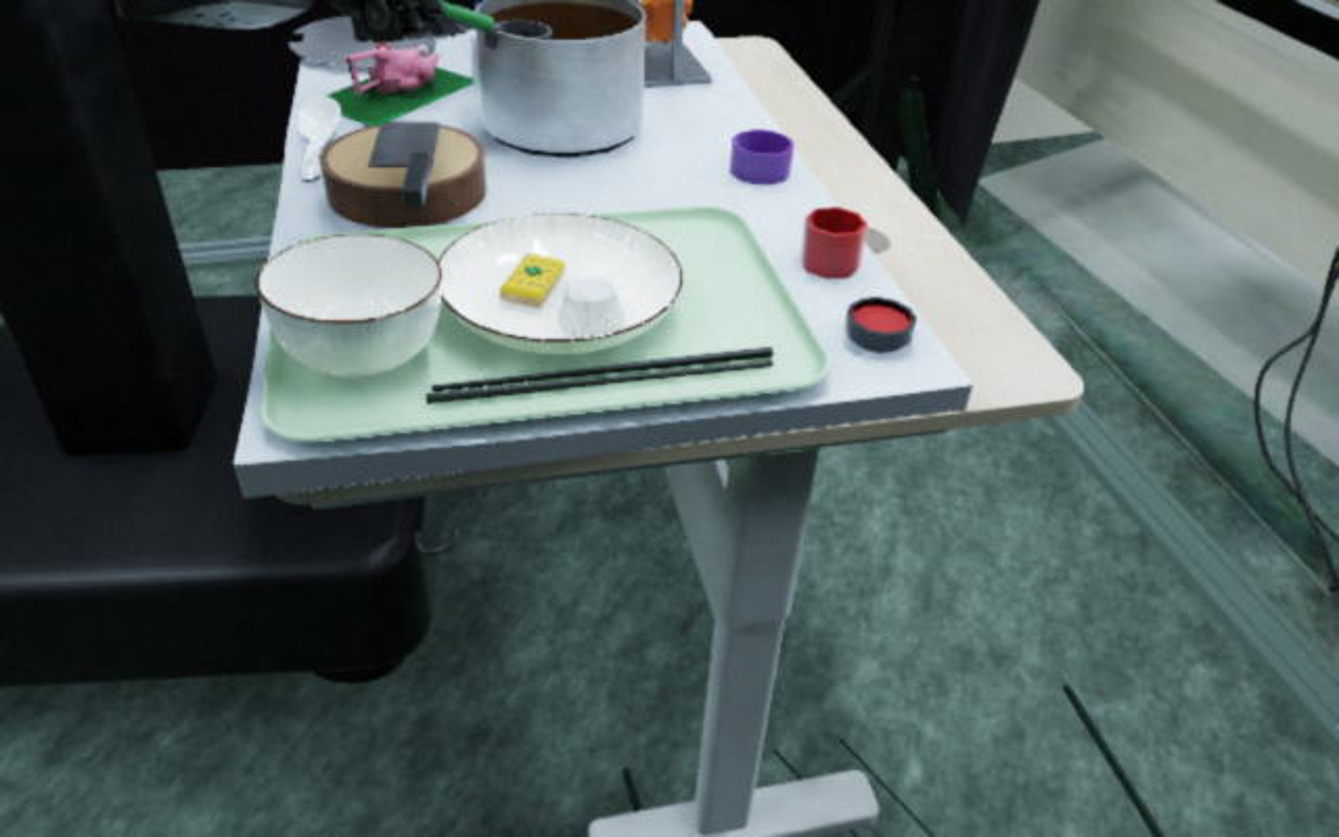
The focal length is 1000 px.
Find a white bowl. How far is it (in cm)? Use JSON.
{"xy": [388, 300], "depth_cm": 71.2}
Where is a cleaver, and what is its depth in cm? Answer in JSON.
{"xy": [394, 147], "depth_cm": 88.3}
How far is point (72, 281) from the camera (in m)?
1.041
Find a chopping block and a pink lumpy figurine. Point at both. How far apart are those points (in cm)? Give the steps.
Chopping block: pixel (459, 151), depth ~ 88.7 cm
Pink lumpy figurine: pixel (394, 76), depth ~ 103.7 cm
Offset across the image ~ 15.4 cm
Depth offset = 103.7 - 88.7 = 15.0 cm
Total distance = sqrt(offset across the image**2 + depth offset**2) = sqrt(15.4**2 + 15.0**2) = 21.5 cm
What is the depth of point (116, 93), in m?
1.030
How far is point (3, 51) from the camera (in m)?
0.894
